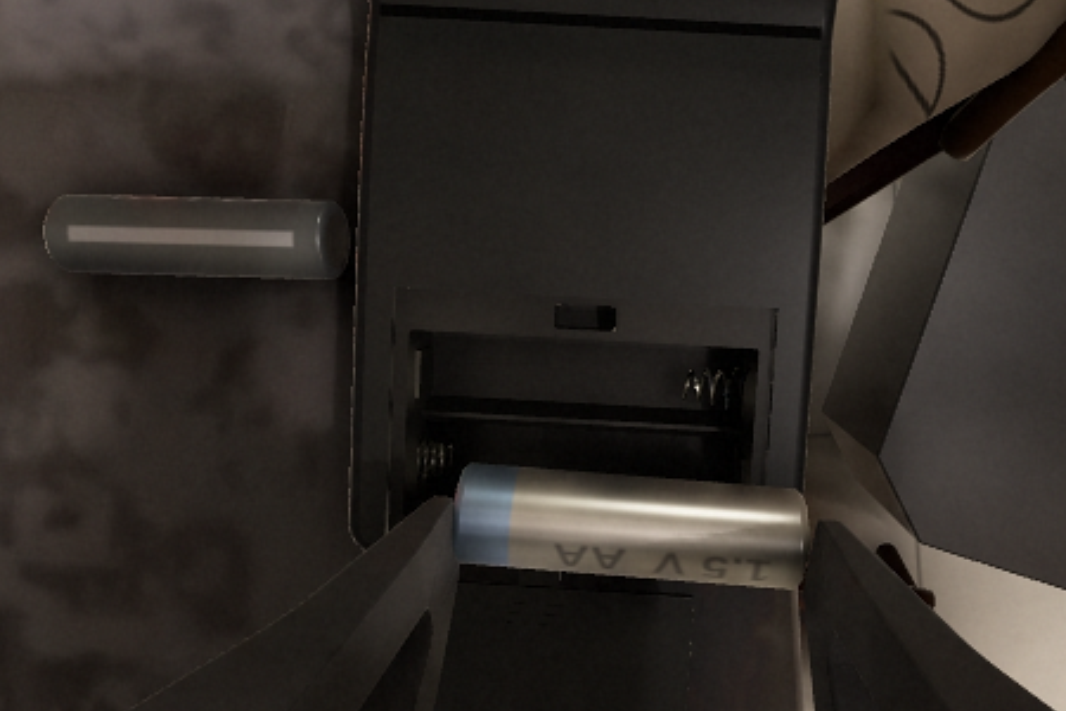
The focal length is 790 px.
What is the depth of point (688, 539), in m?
0.107
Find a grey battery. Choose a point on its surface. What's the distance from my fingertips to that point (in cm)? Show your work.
Where the fingertips would meet: at (633, 542), depth: about 11.1 cm
Grey battery: at (112, 247), depth: about 13.7 cm
Ahead = object depth - fingertip depth = 13.7 - 11.1 = 2.6 cm
Right of the fingertips: about -9.0 cm
Down from the fingertips: about -4.4 cm
Distance = sqrt(ahead^2 + right^2 + down^2) = sqrt(2.6^2 + (-9.0)^2 + (-4.4)^2) = 10.3 cm
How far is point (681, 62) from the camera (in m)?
0.125
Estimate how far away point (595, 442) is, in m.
0.145
